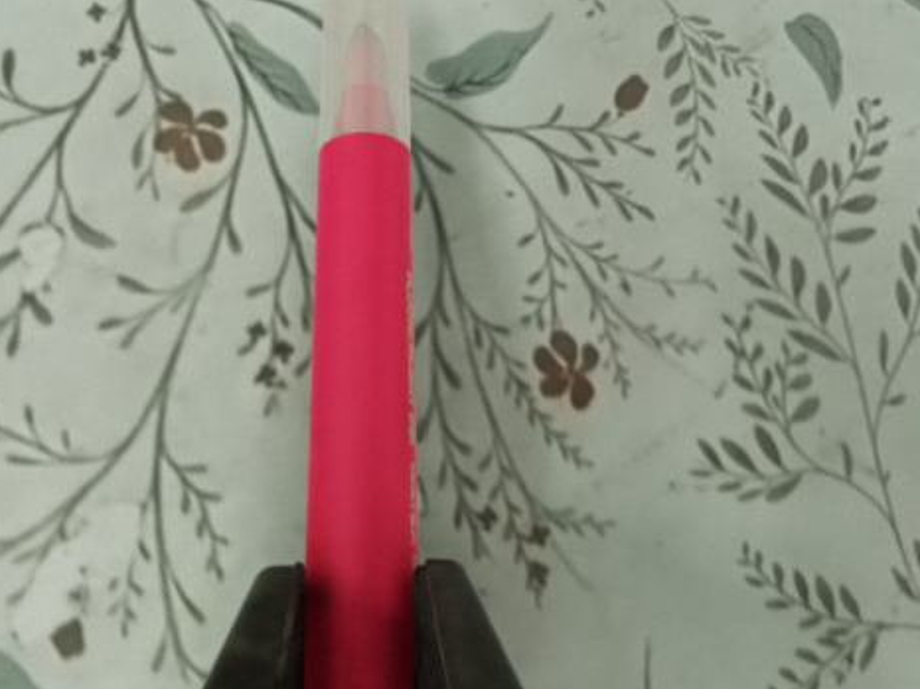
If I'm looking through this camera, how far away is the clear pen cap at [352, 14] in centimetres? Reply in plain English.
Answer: I'd say 13 centimetres.
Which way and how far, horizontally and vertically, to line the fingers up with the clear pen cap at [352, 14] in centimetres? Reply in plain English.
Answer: Correction is 0 centimetres to the left and 6 centimetres up.
